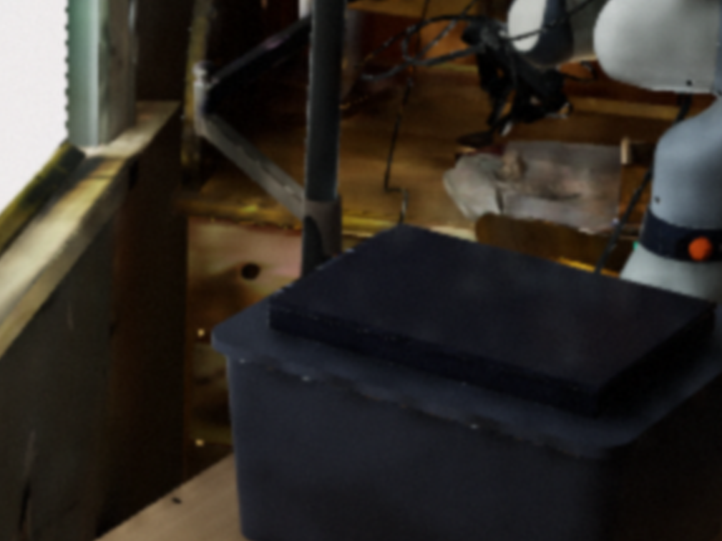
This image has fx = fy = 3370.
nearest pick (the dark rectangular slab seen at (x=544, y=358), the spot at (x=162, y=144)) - The dark rectangular slab seen at (x=544, y=358)
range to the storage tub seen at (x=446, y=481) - 3.17 meters
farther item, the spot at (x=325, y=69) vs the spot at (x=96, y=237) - The spot at (x=96, y=237)
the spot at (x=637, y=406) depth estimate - 3.15 meters
